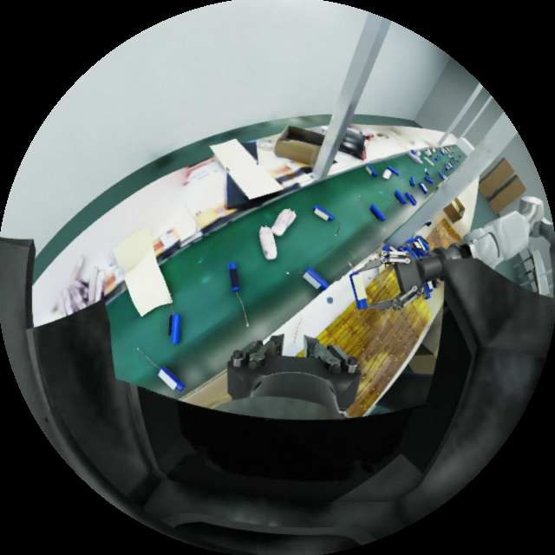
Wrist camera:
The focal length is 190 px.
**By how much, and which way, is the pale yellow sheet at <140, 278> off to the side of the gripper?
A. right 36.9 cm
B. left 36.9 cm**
B

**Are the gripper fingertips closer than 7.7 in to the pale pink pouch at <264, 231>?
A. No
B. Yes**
A

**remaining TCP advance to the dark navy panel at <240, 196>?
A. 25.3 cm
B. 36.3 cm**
A

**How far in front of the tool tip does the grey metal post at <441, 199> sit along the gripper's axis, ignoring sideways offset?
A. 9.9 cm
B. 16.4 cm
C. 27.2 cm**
A

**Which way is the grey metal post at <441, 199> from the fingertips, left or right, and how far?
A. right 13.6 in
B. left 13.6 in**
A

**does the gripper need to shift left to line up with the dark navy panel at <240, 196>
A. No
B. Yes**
B

